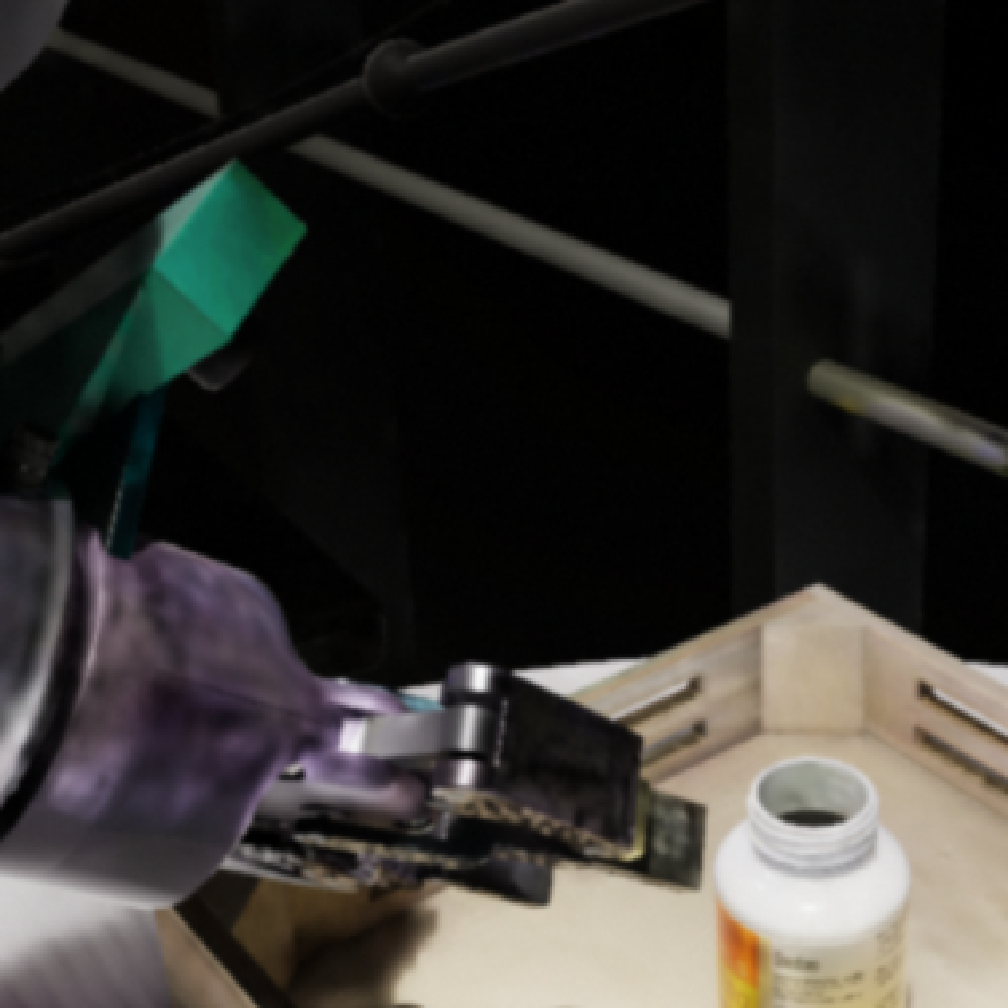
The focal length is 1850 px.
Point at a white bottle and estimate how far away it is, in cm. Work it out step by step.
Location: (773, 872)
Opposite edges: (716, 935), (908, 935)
Size in pixels = 908 - 716 = 192 px
Real size ≈ 5.4 cm
Depth = focal length × real size / size in pixels = 1850 × 5.4 / 192 = 52.0 cm
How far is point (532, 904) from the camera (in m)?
0.49
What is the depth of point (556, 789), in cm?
38.4
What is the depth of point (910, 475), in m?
1.59
